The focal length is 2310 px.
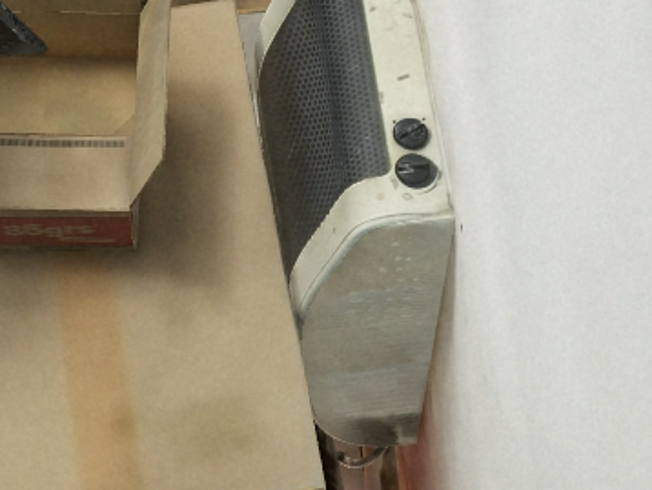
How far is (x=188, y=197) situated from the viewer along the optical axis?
7.837 feet

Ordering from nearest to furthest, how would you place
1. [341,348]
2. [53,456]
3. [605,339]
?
[605,339] → [53,456] → [341,348]

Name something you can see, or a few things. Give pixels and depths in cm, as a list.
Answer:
- large cardboard box [59,379]: 227.9 cm
- wall heater [343,248]: 221.7 cm

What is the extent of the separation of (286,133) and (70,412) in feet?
1.197

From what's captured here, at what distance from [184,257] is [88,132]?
0.610ft

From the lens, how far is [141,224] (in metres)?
2.371

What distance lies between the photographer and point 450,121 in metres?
2.159

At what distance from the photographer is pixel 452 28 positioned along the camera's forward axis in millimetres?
2093

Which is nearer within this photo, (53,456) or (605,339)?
(605,339)

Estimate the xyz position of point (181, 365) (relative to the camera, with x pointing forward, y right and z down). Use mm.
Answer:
(2288, -143, 119)

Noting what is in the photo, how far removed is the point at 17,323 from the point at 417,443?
530 mm

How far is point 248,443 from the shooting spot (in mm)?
2245

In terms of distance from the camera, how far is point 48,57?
247.6 centimetres

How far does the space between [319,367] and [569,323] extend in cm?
75.8

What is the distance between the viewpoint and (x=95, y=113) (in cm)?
244.0

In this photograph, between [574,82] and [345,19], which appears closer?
[574,82]

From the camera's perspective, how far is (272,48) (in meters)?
2.429

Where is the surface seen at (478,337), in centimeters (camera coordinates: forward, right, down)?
(212.7, 14.0, 8.5)
